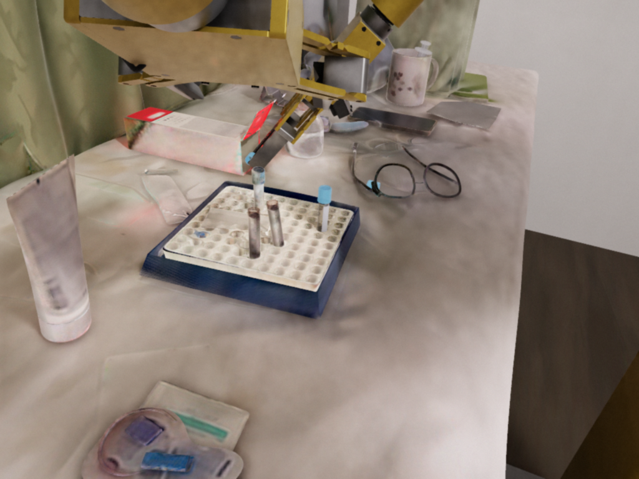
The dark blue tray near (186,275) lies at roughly 46.0 cm from the camera.
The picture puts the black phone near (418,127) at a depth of 87.9 cm.
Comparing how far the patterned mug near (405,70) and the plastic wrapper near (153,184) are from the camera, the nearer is the plastic wrapper.
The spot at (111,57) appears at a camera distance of 71.2 cm.
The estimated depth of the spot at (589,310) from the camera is 153.7 cm.
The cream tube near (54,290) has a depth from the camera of 36.1 cm.
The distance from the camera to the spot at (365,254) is 53.2 cm.
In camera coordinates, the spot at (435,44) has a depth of 105.6 cm.
